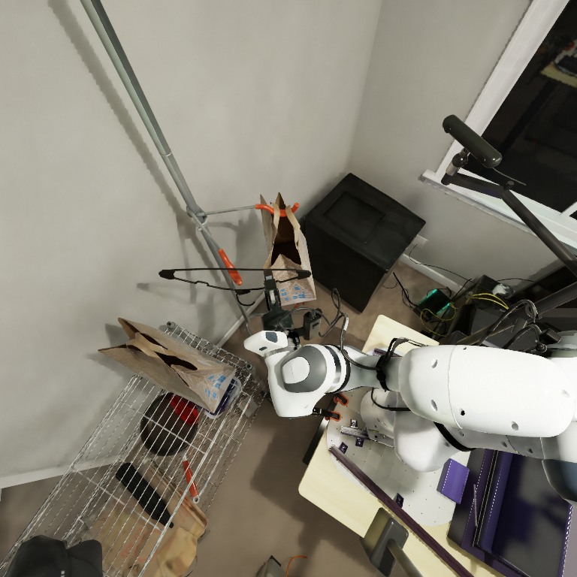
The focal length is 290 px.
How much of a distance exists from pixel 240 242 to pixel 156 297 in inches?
20.26

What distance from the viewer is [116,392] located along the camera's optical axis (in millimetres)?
1376

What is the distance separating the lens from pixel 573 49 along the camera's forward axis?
3.308 ft

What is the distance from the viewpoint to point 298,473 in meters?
1.809

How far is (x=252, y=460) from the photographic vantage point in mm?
1846

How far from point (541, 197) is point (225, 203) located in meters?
1.523

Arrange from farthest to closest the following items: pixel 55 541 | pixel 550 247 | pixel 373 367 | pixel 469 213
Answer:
pixel 469 213
pixel 55 541
pixel 550 247
pixel 373 367

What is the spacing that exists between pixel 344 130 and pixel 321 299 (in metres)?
1.185

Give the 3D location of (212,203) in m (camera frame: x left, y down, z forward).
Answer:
(0.309, -0.346, 1.182)

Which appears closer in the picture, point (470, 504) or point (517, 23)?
point (470, 504)

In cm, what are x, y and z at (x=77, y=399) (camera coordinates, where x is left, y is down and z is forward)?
(86.0, 45.1, 117.3)

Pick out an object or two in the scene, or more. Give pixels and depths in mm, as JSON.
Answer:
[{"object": "baseball cap", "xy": [93, 550], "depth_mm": 874}, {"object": "black clothes hanger", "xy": [169, 273], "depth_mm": 770}, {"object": "brown paper bag", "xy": [186, 371], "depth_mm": 853}, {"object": "wire rack", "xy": [258, 381], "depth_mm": 1383}, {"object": "black storage box", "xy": [360, 248], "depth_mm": 1675}, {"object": "pole stand", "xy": [125, 70], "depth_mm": 537}]

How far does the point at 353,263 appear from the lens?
1.802 m

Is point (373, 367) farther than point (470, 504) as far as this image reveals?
No

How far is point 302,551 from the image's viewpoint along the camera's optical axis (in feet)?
5.413

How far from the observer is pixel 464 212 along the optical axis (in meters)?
1.747

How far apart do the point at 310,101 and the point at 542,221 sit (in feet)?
4.306

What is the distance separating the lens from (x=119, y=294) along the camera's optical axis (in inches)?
41.06
